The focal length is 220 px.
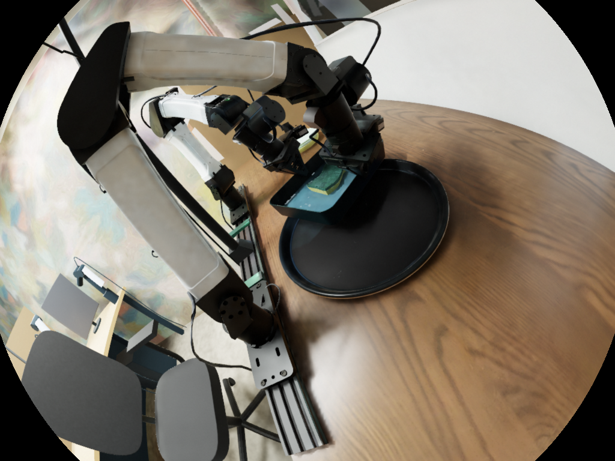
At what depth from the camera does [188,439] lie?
48.0 centimetres

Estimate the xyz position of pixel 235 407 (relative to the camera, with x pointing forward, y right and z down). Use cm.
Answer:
(87.3, -37.7, 92.8)

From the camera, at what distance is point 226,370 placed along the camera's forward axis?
1.199 meters

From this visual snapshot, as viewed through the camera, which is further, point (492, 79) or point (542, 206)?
point (492, 79)

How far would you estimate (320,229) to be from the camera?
0.481 metres

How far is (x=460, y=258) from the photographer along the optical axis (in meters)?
0.278

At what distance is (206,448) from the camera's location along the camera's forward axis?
437 mm

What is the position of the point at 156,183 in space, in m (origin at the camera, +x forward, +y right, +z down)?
(0.180, -0.147, -0.045)

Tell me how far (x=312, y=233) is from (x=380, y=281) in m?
0.202

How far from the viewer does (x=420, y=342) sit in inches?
9.35

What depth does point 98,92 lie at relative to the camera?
0.337ft

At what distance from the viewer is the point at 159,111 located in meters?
0.440

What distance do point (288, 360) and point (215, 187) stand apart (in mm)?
533

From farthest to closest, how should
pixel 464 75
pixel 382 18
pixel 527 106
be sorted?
1. pixel 382 18
2. pixel 464 75
3. pixel 527 106

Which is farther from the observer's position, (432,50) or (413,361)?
(432,50)

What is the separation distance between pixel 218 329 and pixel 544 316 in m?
1.773

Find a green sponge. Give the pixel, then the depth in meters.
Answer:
(323,180), 0.486 meters

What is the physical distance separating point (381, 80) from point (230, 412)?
1897 mm
